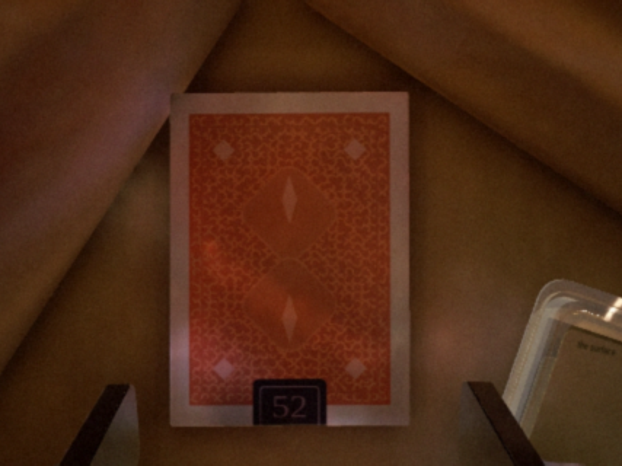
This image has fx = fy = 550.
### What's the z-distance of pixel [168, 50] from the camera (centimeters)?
Around 13.7 centimeters

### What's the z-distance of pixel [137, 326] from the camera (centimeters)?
Around 16.7 centimeters

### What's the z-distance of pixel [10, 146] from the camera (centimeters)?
Around 9.7 centimeters

